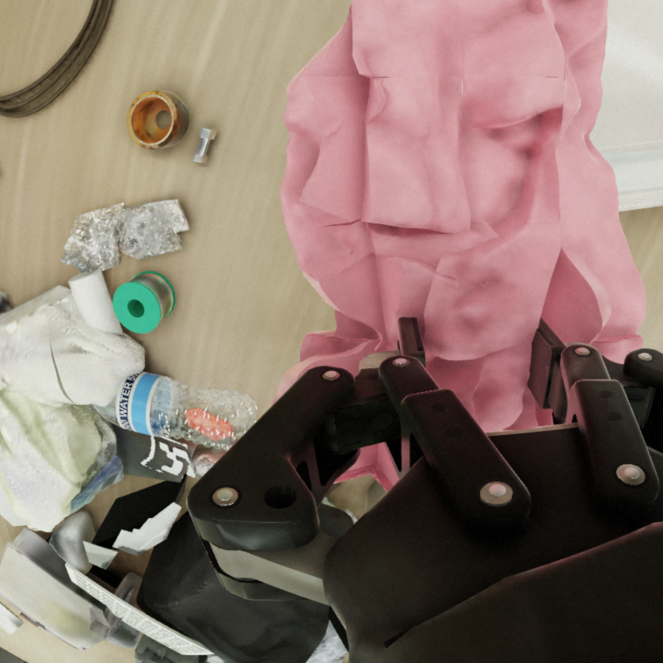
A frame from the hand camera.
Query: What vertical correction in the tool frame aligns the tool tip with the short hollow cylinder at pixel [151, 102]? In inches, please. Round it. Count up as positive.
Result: 4
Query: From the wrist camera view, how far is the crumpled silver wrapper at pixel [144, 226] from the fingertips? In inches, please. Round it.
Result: 13
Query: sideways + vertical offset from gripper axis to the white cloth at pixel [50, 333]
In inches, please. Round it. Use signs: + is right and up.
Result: (-14, -3)
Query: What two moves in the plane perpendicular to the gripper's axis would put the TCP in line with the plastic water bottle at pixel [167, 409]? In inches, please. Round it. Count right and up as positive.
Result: (-9, -6)
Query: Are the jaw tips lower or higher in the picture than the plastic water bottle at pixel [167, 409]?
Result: higher
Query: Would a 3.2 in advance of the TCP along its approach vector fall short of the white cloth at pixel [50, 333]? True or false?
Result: true
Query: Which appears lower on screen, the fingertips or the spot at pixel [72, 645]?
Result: the spot at pixel [72, 645]
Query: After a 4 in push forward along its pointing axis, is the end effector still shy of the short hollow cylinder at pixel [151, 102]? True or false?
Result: true
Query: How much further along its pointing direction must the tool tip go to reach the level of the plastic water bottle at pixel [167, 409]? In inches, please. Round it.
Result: 7
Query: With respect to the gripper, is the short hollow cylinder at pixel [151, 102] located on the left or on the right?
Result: left
